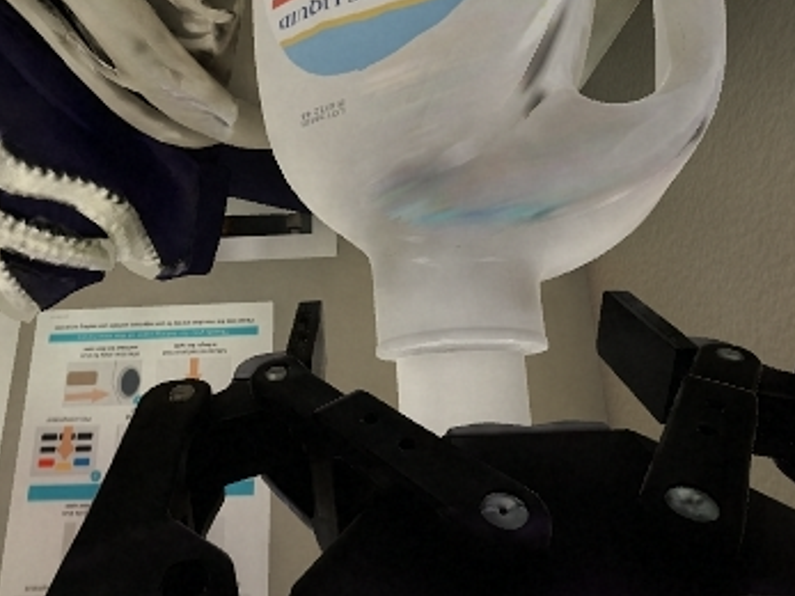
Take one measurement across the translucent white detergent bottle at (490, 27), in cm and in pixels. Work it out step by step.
True size ≈ 16.8 cm
Edge pixels: (254, 39), (726, 17)
Apparent size = √((726 − 254)² + (39 − 17)²) = 473 px
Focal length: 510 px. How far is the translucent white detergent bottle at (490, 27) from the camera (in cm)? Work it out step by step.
Depth = focal length × true size / apparent size = 510 × 16.8 / 473 = 18.1 cm
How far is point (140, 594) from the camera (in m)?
0.062
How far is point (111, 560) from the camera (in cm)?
6.6
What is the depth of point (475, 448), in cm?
8.9
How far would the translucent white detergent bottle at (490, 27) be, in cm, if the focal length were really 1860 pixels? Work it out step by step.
Depth = focal length × true size / apparent size = 1860 × 16.8 / 473 = 66.1 cm
